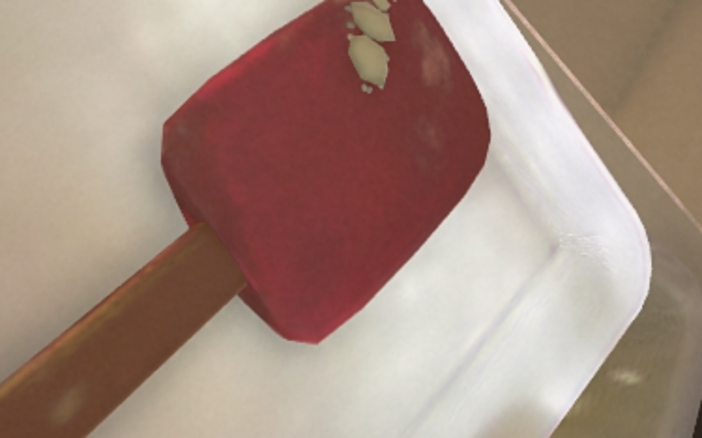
Q1. Can you tell if the red spatula at (x=311, y=221) is more than 50 cm away from the camera?
A1. no

Q2. When you look at this picture and think about how far things are from the camera, which would you say is nearer, point (x=590, y=253) or point (x=575, y=414)?
A2. point (x=590, y=253)

Q3. Out of point (x=446, y=150) and point (x=188, y=397), which one is the farther away?
A3. point (x=446, y=150)

Q4. From this vantage point, how far off is point (x=10, y=321)? A rough figure will do.
A4. approx. 25 cm

Q5. Let me know the depth of point (x=199, y=88). A rough figure will do.
A5. approx. 28 cm

Q6. How far away does point (x=238, y=68) sit from the point where this was shot? A rough figure will do.
A6. approx. 28 cm

Q7. Distance, point (x=590, y=253) to the red spatula at (x=311, y=221)? A rough figure will do.
A7. approx. 10 cm

